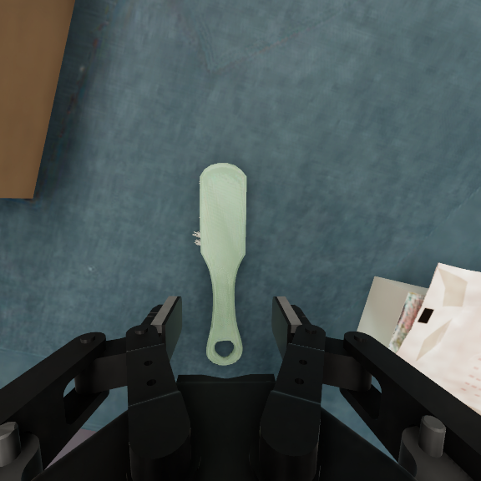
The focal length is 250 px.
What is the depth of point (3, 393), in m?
0.071
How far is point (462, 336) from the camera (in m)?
0.169
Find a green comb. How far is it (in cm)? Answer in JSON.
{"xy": [231, 199], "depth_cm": 18.3}
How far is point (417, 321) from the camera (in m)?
0.176
